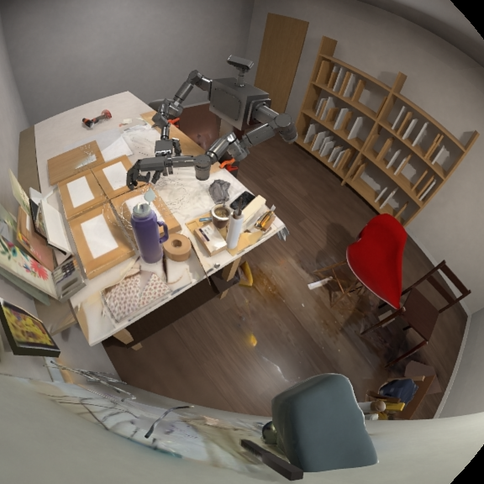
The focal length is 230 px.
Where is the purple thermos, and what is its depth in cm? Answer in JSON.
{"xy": [152, 253], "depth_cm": 93.5}
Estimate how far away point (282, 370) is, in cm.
164.2
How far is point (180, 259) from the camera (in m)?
1.004
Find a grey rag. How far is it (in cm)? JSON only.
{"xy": [215, 192], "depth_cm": 124.3}
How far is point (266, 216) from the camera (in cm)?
115.5
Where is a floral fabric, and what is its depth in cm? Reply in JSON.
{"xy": [129, 289], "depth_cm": 91.8}
